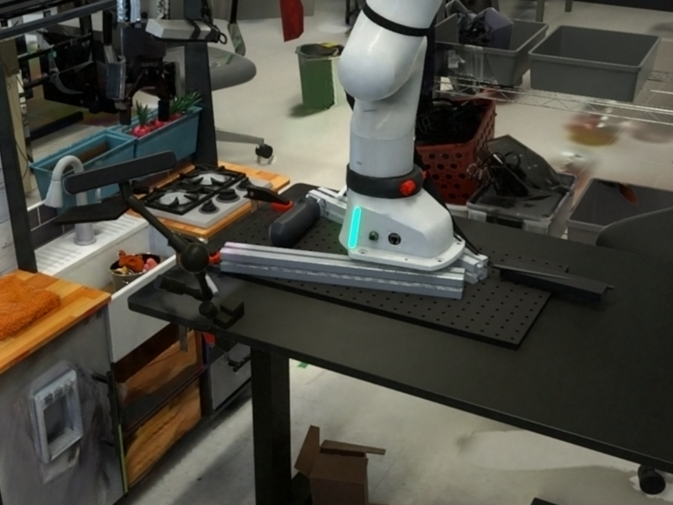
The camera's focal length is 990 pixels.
Depth estimate for the dark gray cylinder located at (x=279, y=229), please. 1.83 m
Guess how far point (x=620, y=75) is from the lens. 2.69 m
Find the difference in distance from the camera, point (x=537, y=466) versus the gray faucet located at (x=52, y=198). 0.36 m
Which is nearer in depth, point (x=188, y=25) or point (x=407, y=465)? Point (x=188, y=25)
the depth at point (x=487, y=137)? 3.32 m
